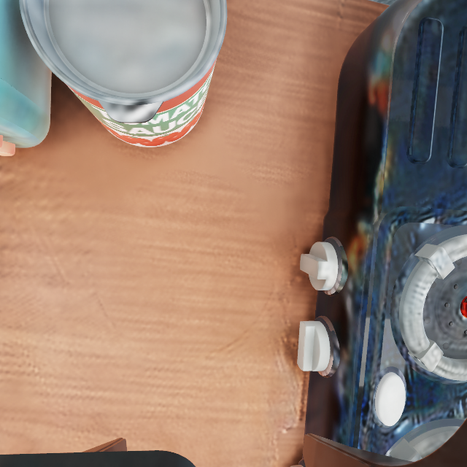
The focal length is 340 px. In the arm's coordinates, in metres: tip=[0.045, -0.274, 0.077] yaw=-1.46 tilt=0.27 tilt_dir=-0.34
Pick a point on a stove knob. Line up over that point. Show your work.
Stove knob: at (319, 263)
Going straight down, the gripper lands at: (203, 370)
Gap right in the picture: about 0.060 m
Gap up in the picture: about 0.071 m
Picture right, in the arm's axes = (cos(yaw), sin(yaw)) = (cos(-1.46), sin(-1.46)) = (0.111, -0.994)
Picture up, in the arm's axes = (-sin(yaw), cos(yaw)) = (0.994, 0.111)
Move = gap right * picture right + gap up * picture up = 0.060 * (0.111, -0.994) + 0.071 * (0.994, 0.111) = (0.077, -0.052) m
Target = tip + move = (0.045, -0.274) + (0.077, -0.052) = (0.122, -0.326) m
Distance to move = sqrt(0.077^2 + (-0.052)^2) = 0.093 m
Lined up to begin with (within 0.02 m)? 0.093 >= 0.02, so no
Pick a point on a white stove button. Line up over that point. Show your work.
White stove button: at (387, 398)
Going straight down, the gripper lands at: (203, 370)
Gap right in the picture: about 0.095 m
Gap up in the picture: about 0.000 m
Picture right, in the arm's axes = (cos(yaw), sin(yaw)) = (cos(-1.46), sin(-1.46)) = (0.111, -0.994)
Picture up, in the arm's axes = (-sin(yaw), cos(yaw)) = (0.994, 0.111)
Move = gap right * picture right + gap up * picture up = 0.095 * (0.111, -0.994) + 0.000 * (0.994, 0.111) = (0.011, -0.094) m
Target = tip + move = (0.045, -0.274) + (0.011, -0.094) = (0.056, -0.368) m
Distance to move = sqrt(0.011^2 + (-0.094)^2) = 0.095 m
Lined up to begin with (within 0.02 m)? 0.095 >= 0.02, so no
